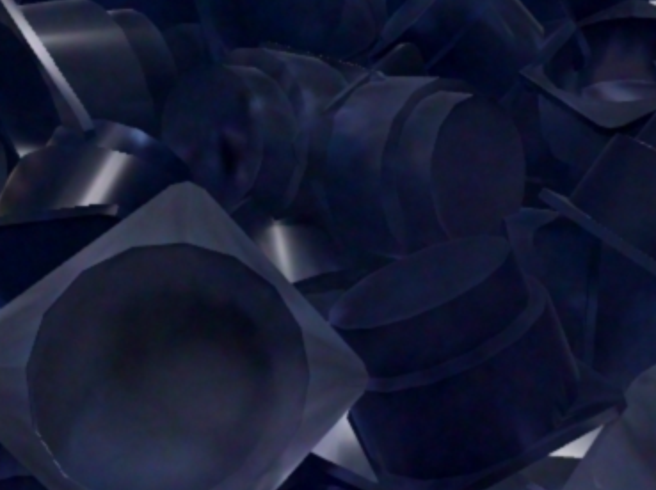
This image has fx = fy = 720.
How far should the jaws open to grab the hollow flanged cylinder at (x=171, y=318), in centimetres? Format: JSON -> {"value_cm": 4.3}
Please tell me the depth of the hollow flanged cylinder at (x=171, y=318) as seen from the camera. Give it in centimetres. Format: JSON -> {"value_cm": 11.9}
